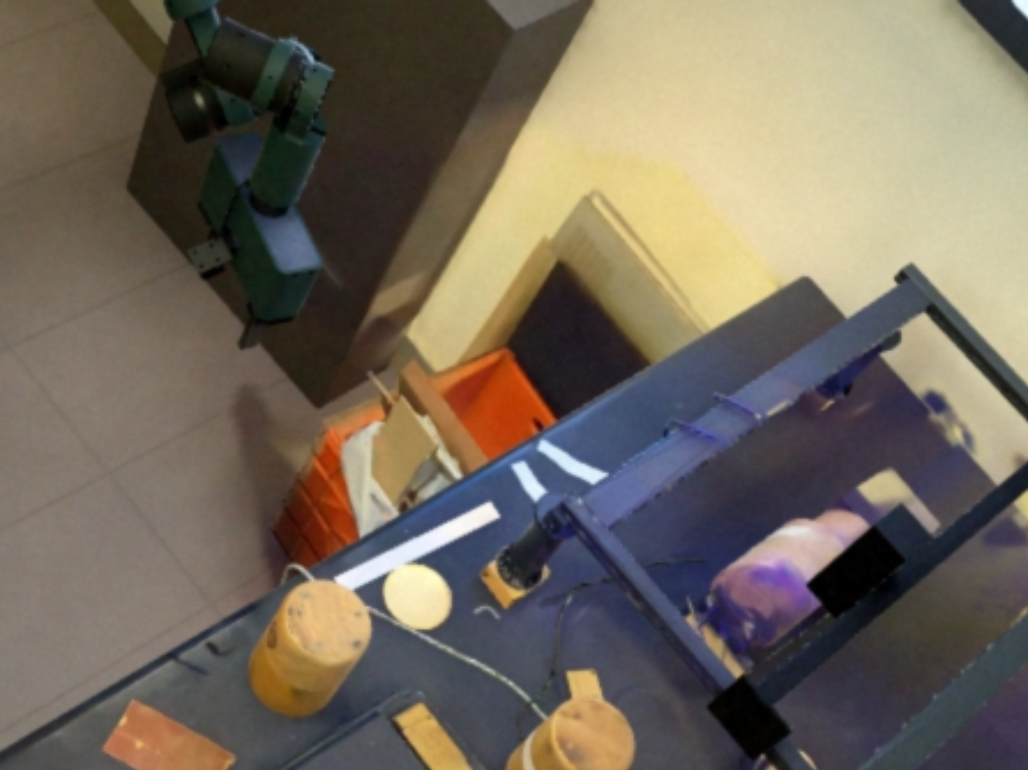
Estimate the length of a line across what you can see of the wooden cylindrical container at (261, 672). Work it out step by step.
True size ≈ 8.3 cm
Opposite edges: (248, 661), (326, 704)
Apparent size = sqrt((326 - 248)^2 + (704 - 661)^2) = 89 px
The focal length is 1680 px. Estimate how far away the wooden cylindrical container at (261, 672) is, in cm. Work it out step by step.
Distance = focal length * true size / apparent size = 1680 * 8.3 / 89 = 156.7 cm
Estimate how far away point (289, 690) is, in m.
1.542
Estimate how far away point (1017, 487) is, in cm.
170.4
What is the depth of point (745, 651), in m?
1.765
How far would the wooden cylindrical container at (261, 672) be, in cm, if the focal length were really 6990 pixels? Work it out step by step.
Distance = focal length * true size / apparent size = 6990 * 8.3 / 89 = 651.9 cm
